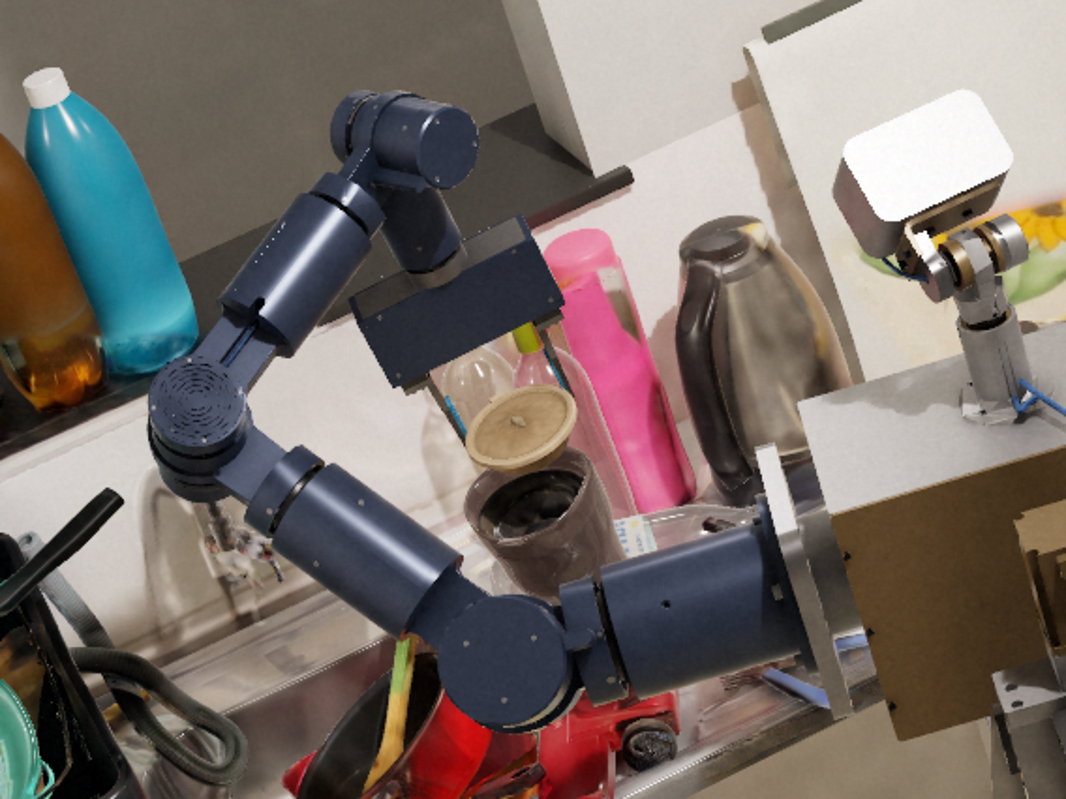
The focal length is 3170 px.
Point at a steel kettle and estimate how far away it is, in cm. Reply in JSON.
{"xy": [766, 332], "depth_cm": 295.1}
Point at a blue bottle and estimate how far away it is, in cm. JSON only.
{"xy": [151, 289], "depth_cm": 295.3}
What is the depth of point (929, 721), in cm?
228.8
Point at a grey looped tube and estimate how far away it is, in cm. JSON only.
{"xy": [192, 766], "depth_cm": 291.1}
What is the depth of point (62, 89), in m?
2.887
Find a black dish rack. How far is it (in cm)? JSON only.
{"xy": [59, 694], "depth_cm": 263.2}
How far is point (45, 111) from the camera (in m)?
2.885
